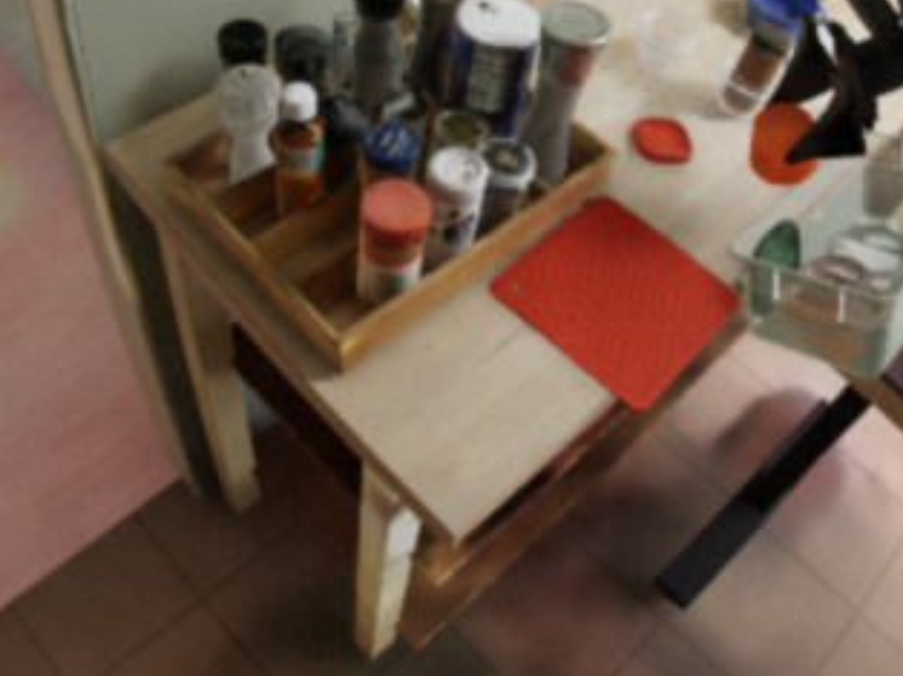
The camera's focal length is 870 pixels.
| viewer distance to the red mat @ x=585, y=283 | 32.4 inches |
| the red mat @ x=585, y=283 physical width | 7.3 inches |
